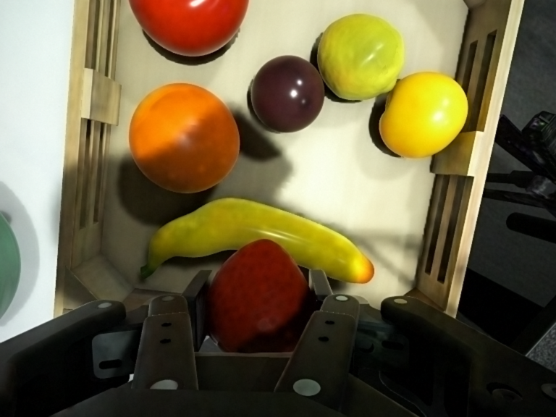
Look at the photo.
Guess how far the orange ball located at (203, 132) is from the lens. 20.9 cm
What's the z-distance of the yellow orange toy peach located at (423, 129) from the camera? 23.6 cm
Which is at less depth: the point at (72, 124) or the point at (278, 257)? the point at (278, 257)
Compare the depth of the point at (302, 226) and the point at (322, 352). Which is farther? the point at (302, 226)
